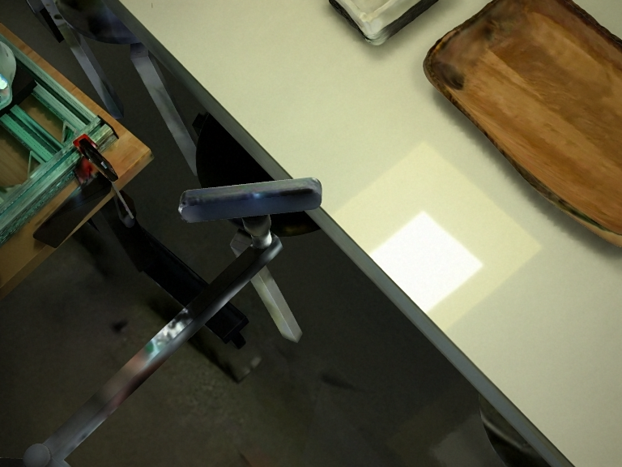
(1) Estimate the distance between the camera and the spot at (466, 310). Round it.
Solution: About 1.9 m
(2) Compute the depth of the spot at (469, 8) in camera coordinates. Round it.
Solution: About 2.2 m
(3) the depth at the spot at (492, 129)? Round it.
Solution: About 2.0 m
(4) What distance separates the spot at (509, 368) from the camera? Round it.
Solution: About 1.9 m
